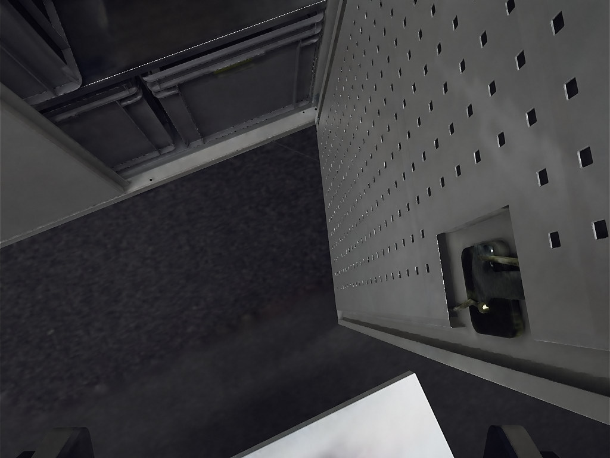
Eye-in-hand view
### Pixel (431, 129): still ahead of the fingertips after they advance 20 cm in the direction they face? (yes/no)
yes

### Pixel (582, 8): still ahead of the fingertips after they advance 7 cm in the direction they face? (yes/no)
yes

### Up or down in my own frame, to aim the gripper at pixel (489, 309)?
down

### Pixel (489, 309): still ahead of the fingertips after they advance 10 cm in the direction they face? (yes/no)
yes

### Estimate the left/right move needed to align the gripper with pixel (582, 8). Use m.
right: 0.142 m

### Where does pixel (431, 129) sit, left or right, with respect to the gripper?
right

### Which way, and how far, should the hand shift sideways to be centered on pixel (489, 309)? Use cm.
right: 15.4 cm

